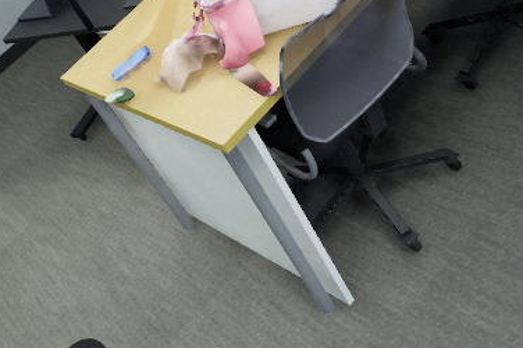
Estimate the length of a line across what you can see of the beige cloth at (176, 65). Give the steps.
Physical span ≈ 21.7 cm
Edges: (156, 82), (212, 37)
Span in the image = √((212 − 156)² + (82 − 37)²) = 72 px
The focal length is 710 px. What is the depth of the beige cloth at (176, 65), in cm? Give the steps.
Distance = focal length × physical span / span in the image = 710 × 21.7 / 72 = 214.0 cm
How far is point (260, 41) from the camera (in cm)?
198.3
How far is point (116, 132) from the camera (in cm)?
262.0
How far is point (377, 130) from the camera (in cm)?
214.8
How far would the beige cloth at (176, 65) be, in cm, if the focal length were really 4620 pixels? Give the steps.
Distance = focal length × physical span / span in the image = 4620 × 21.7 / 72 = 1392.4 cm
